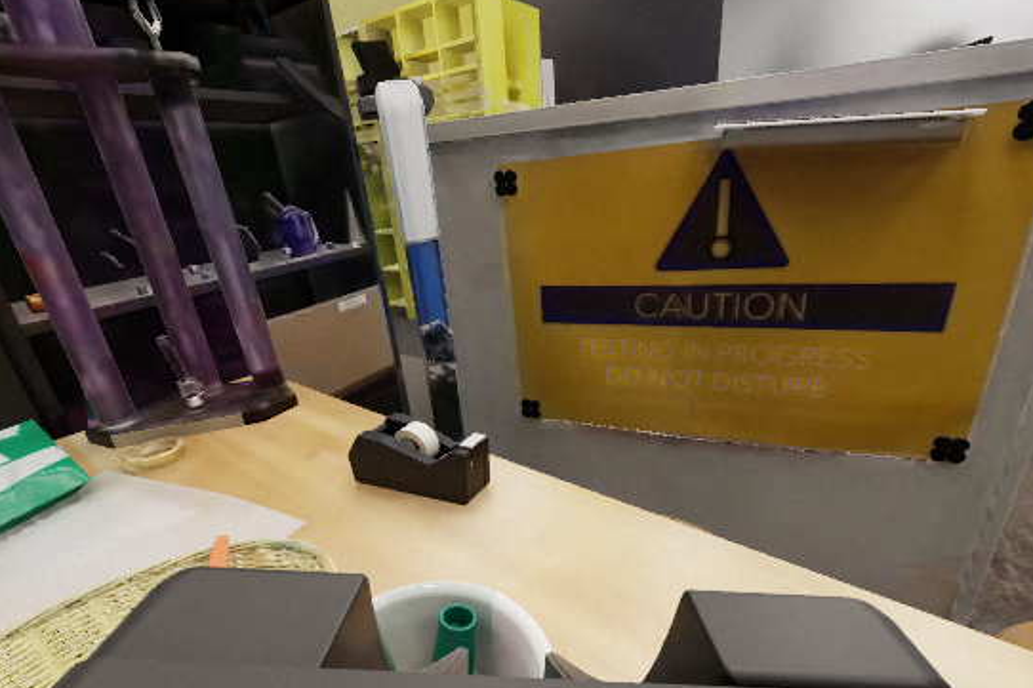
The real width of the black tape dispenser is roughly 7.1 centimetres.
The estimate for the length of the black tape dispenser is 14.0 centimetres.
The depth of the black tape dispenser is 45.4 centimetres.
